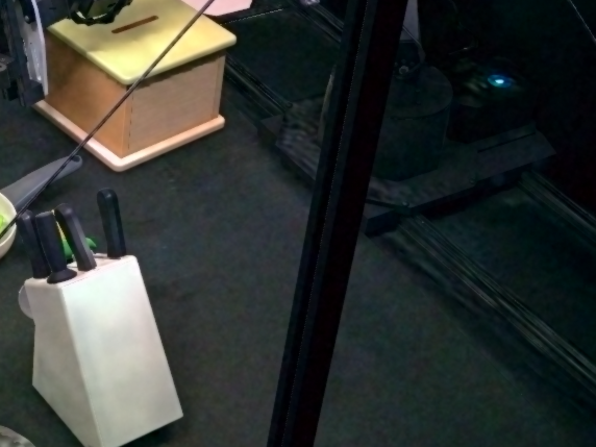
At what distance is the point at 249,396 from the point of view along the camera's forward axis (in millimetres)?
1188

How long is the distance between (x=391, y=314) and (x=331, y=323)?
1.742 ft

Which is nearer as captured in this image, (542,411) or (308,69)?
(542,411)

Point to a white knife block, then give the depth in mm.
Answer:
(92, 377), 1077 mm

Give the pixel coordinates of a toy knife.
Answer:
(114, 225)

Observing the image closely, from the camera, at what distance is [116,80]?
1.368 meters

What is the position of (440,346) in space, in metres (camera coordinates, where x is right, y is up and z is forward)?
(0.127, -0.110, 1.273)

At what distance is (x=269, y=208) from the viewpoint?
139.9cm

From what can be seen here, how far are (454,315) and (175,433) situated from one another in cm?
31.0

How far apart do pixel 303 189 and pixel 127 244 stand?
0.206 metres

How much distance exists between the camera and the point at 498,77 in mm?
1510

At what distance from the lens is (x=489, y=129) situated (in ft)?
4.897

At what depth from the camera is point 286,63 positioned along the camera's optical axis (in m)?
1.625

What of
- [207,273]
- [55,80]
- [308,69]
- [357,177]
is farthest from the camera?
[308,69]

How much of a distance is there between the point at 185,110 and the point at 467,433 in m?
0.465

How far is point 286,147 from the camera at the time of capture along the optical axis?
1.428 meters

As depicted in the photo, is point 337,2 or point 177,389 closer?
point 177,389

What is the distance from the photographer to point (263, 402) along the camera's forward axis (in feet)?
3.886

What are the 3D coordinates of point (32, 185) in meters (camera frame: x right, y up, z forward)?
(-0.248, 0.035, 1.318)
